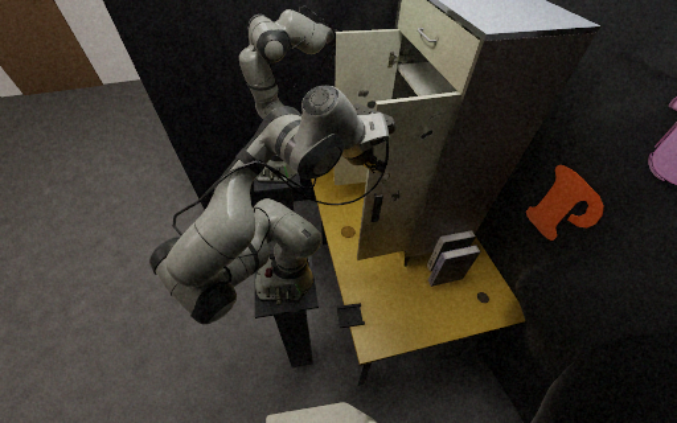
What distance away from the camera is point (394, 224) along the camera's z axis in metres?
1.224

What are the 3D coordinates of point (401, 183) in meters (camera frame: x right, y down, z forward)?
(0.216, -0.098, 1.044)

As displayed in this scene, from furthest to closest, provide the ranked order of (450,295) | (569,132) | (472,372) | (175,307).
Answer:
(175,307)
(472,372)
(450,295)
(569,132)

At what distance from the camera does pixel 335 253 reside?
1.553 meters

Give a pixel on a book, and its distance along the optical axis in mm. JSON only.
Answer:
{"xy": [447, 267], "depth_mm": 1322}

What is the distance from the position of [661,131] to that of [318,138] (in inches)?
34.93

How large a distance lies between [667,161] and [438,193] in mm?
583

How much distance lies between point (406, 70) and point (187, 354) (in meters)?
2.034

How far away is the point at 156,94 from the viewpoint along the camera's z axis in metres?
1.828

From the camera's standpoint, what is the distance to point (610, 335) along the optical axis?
0.872m

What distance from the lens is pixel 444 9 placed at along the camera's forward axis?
0.830m

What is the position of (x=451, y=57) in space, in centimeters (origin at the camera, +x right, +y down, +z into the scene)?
(31.3, -42.7, 84.1)

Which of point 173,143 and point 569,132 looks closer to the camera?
point 569,132

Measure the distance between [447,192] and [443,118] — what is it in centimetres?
31.8

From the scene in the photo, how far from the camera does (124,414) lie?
170.2cm

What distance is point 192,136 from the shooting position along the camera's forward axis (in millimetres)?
2082

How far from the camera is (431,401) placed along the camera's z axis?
1.773 m

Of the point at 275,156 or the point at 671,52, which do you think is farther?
the point at 275,156
